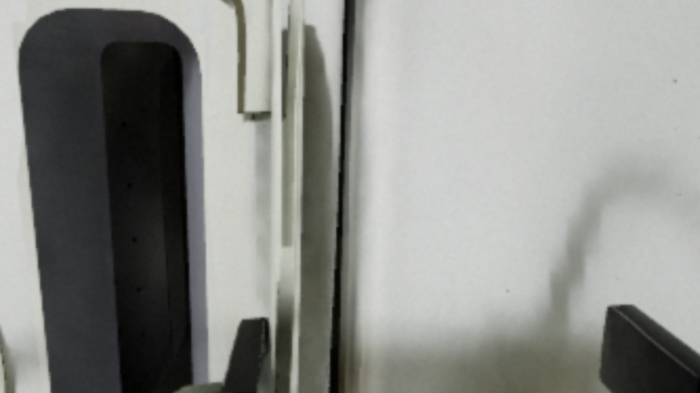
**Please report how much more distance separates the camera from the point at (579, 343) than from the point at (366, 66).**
1.8 inches

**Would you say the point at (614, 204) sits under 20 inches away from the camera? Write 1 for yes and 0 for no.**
1

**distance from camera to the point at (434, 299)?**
10.9 inches

